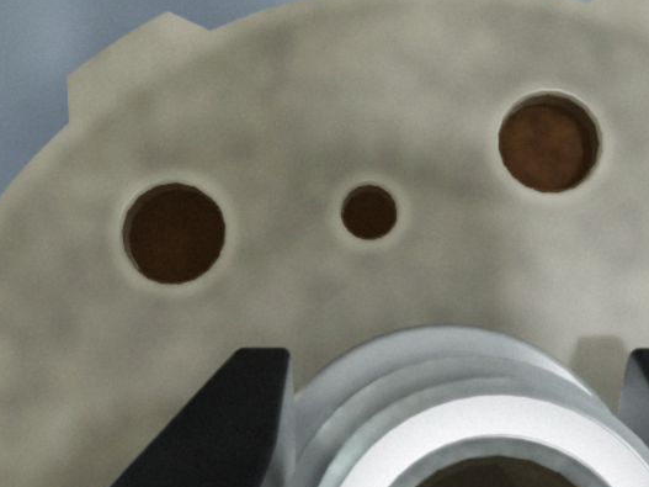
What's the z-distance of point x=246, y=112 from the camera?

9.6 centimetres

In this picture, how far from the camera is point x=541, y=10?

9.7 centimetres

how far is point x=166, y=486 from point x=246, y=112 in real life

4.3 centimetres

